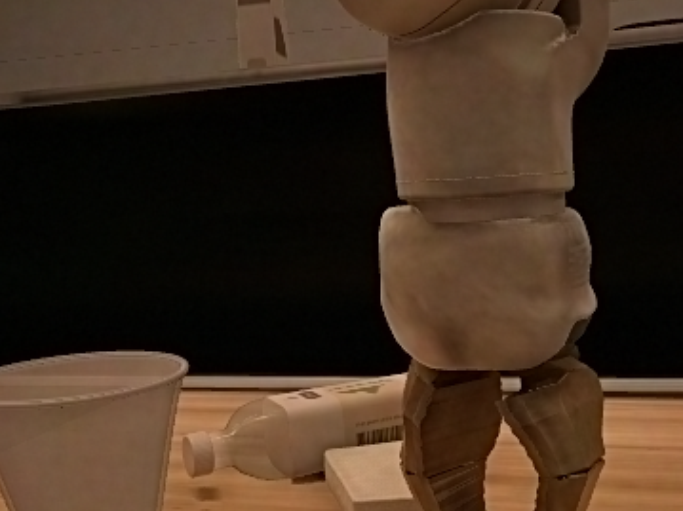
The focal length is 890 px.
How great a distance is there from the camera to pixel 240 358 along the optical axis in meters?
1.26

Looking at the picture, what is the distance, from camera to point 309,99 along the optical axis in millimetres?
1187

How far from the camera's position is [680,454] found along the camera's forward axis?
628 mm

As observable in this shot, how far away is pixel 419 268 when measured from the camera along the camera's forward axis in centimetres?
36.9

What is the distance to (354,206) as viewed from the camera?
118.2 centimetres

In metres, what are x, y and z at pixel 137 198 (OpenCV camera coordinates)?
(-0.290, -0.082, 1.284)

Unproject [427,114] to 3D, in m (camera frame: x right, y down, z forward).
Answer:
(0.035, -0.058, 0.361)

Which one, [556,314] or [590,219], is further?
[590,219]

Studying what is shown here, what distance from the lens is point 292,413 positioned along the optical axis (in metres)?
0.63

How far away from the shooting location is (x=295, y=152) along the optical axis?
3.940ft

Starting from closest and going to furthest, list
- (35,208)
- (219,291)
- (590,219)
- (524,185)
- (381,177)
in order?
(524,185) < (590,219) < (381,177) < (219,291) < (35,208)

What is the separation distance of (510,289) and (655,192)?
77.8cm

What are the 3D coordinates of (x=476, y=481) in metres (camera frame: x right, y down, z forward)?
(0.067, 0.112, 0.436)

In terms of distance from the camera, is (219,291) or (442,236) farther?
(219,291)

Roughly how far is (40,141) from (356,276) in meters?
0.52

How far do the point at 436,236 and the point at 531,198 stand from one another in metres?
0.04

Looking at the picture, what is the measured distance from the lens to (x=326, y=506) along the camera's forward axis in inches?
22.72

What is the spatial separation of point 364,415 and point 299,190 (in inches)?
23.44

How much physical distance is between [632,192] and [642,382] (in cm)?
23.2

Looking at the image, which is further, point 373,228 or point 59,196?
point 59,196

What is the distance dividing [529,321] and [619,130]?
778 mm

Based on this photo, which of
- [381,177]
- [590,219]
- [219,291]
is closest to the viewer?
[590,219]

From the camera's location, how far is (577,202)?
1089 mm
